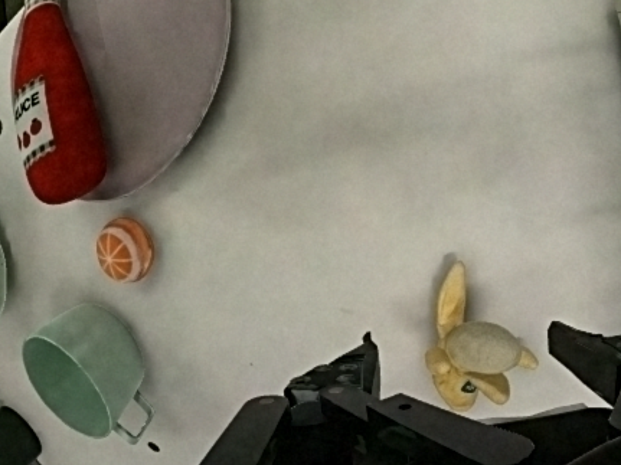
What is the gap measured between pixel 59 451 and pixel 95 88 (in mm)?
635

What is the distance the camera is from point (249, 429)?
0.08 m

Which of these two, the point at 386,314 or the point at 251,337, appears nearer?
the point at 386,314

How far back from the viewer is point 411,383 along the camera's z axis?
332 mm

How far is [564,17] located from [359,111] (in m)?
0.17

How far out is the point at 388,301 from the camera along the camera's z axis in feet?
1.02

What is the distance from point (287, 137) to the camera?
11.40 inches

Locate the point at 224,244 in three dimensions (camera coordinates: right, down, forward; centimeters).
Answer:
(-7.4, 0.9, 32.9)

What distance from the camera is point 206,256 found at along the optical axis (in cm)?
33.7

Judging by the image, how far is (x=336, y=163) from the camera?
0.29m

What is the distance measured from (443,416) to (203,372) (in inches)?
14.31

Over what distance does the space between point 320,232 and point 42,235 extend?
0.33 meters

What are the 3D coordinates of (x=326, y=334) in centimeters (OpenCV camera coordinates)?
(1.3, 8.9, 33.4)

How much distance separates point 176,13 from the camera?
275 millimetres

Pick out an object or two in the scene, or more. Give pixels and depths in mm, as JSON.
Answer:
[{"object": "green mug", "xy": [85, 341], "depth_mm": 325}, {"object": "plush banana", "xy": [457, 364], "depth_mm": 262}, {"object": "red sauce bottle", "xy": [51, 87], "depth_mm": 253}, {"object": "orange", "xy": [124, 252], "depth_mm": 311}]

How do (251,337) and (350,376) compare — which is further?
(251,337)

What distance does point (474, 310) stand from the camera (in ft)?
0.97
